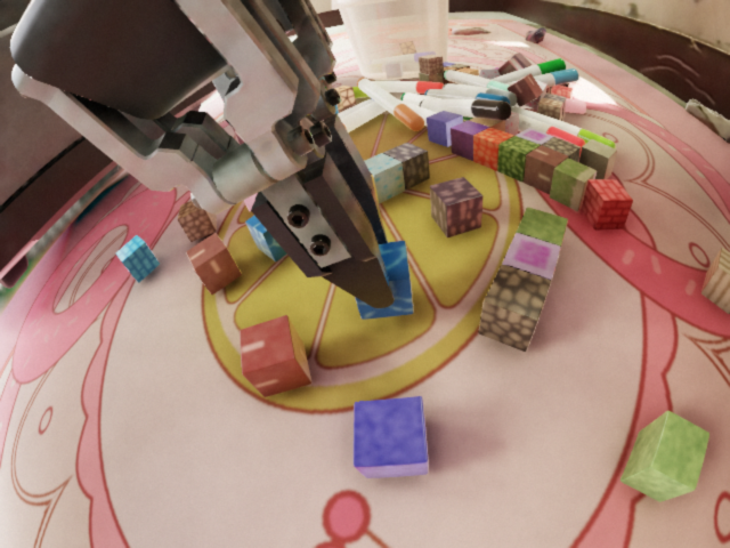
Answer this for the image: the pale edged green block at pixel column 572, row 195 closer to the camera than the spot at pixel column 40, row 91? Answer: No
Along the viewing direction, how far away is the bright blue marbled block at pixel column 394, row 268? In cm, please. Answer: 11.4 cm
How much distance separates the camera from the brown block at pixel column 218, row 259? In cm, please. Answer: 15.6 cm
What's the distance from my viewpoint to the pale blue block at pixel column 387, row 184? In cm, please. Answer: 18.8 cm
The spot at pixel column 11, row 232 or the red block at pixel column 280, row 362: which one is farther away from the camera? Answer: The spot at pixel column 11, row 232
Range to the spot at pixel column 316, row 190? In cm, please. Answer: 7.3 cm
